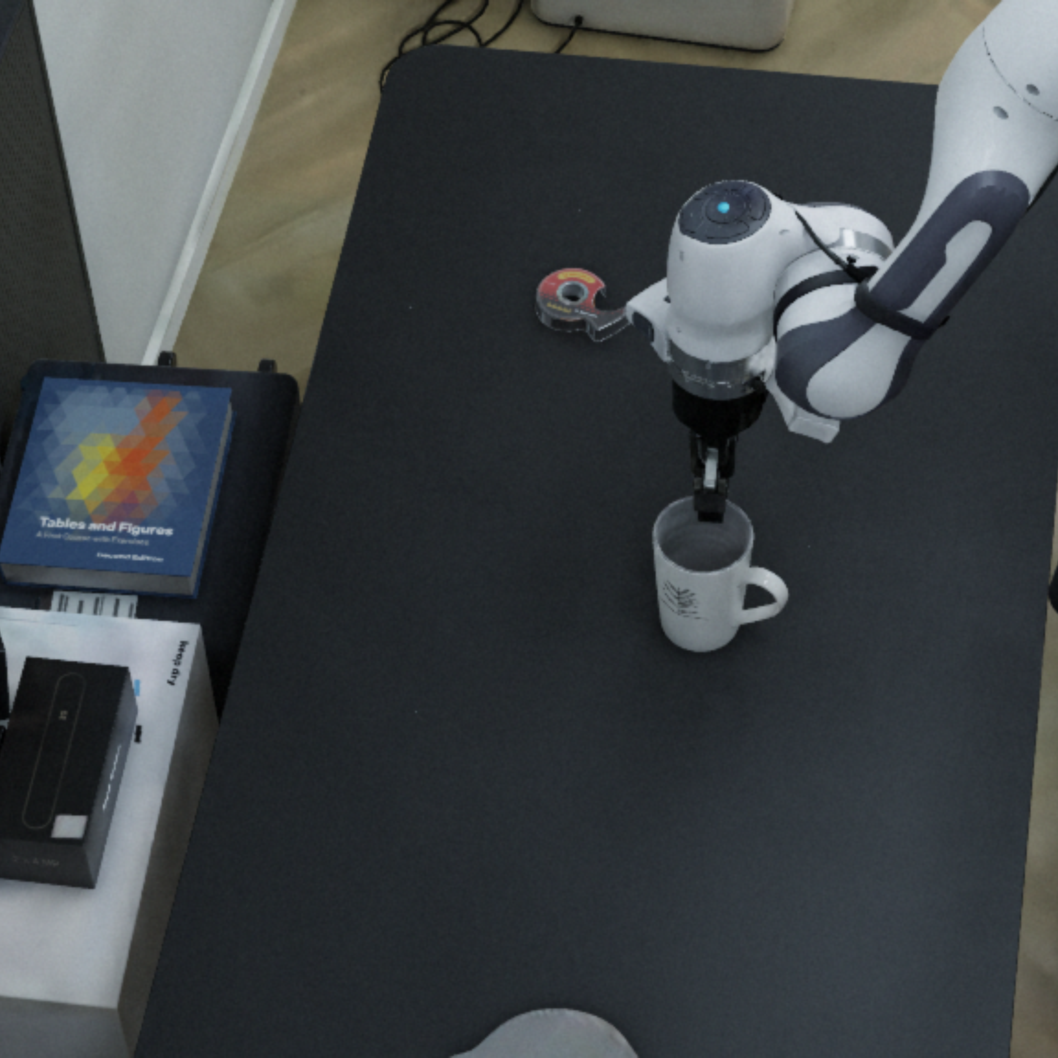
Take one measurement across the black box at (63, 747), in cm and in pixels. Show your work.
Real span: about 21.3 cm
Edges: (31, 881), (84, 663)
Span in pixels = sqrt((84 - 31)^2 + (881 - 663)^2) = 224 px
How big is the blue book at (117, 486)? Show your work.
Real span: about 20.6 cm
Edges: (18, 479), (218, 494)
Span in pixels = sqrt((218 - 18)^2 + (494 - 479)^2) = 201 px
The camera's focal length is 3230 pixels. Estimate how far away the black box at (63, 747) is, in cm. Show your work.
Distance = focal length * real span / span in pixels = 3230 * 21.3 / 224 = 307.1 cm
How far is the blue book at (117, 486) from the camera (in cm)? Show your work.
Distance = focal length * real span / span in pixels = 3230 * 20.6 / 201 = 331.0 cm
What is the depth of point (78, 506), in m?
3.29
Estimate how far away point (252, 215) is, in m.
4.21
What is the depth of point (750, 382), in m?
2.60
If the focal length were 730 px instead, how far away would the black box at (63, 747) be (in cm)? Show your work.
Distance = focal length * real span / span in pixels = 730 * 21.3 / 224 = 69.4 cm
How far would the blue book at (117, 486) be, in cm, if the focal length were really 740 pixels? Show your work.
Distance = focal length * real span / span in pixels = 740 * 20.6 / 201 = 75.8 cm
